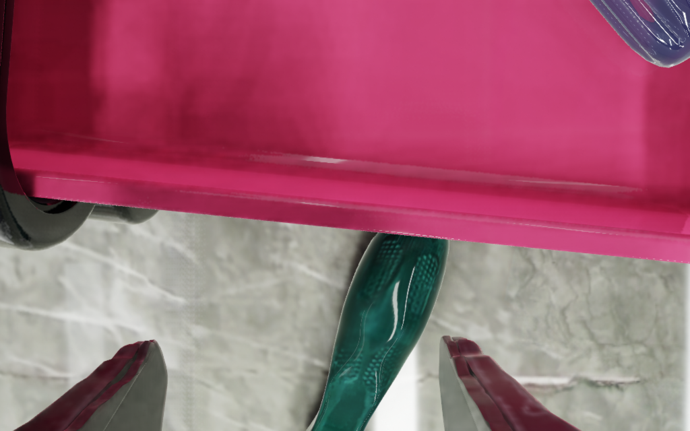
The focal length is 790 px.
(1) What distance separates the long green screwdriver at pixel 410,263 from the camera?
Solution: Approximately 237 mm.
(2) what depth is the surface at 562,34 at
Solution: Approximately 184 mm.
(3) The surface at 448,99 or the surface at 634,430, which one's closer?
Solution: The surface at 448,99.
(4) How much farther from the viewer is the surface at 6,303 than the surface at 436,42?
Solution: Approximately 93 mm.
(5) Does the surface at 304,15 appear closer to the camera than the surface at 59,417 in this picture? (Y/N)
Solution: N.
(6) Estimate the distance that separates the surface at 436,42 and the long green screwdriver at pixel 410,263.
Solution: Approximately 75 mm.
